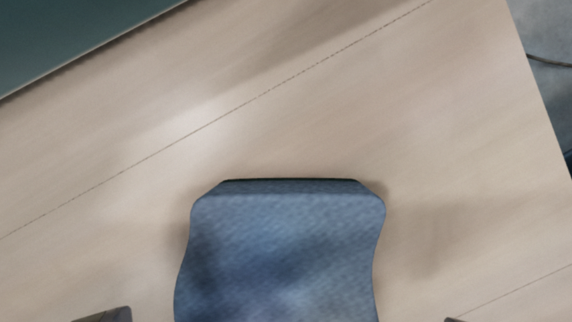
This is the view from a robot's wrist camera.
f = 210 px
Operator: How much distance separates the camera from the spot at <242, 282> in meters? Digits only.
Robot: 0.078
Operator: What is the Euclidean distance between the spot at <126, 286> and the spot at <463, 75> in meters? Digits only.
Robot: 0.192
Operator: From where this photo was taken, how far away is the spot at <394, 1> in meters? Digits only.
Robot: 0.089
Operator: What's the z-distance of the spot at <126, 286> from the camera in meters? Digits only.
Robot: 0.112
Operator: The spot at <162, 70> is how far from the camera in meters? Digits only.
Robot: 0.096
